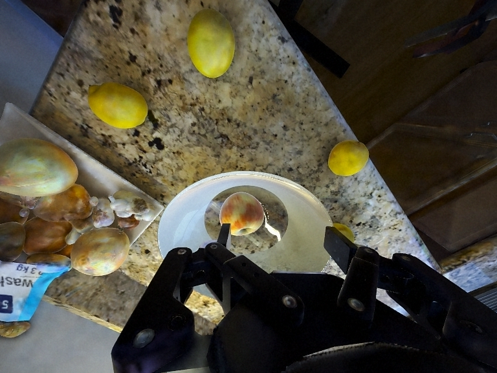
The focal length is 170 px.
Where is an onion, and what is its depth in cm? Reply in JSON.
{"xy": [28, 162], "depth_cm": 23.9}
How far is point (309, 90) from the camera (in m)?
0.273
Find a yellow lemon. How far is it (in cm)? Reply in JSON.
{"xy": [214, 49], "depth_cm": 20.6}
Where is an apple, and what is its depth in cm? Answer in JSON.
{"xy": [235, 213], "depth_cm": 28.0}
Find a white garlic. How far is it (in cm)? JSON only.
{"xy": [131, 203], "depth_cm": 30.7}
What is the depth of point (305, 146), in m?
0.311
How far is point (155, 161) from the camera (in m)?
0.323
